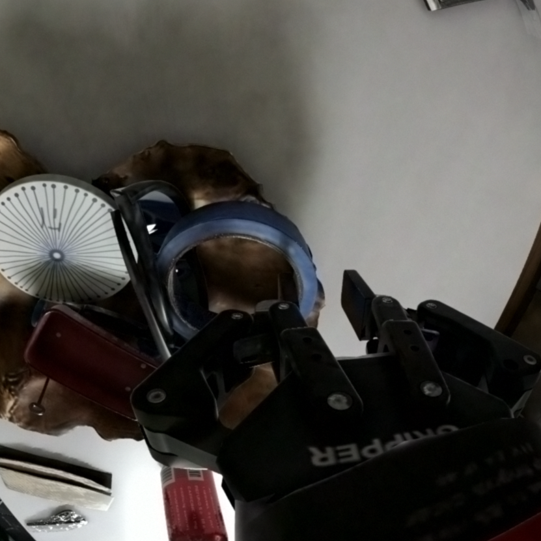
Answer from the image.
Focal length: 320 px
The red soda can at 187,497 is at a depth of 0.28 meters.
The picture puts the round white coaster at 25,240 at a depth of 0.15 meters.
The estimated distance from the small clear bag at 52,520 to the round white coaster at 25,240 is 0.52 meters.
The small clear bag at 52,520 lies at roughly 0.33 meters from the camera.
A straight line from the red soda can at 187,497 to the black sunglasses at 157,198 would be 0.31 meters long.
A string stretched from pixel 26,536 to pixel 514,280 would measure 1.83 meters.
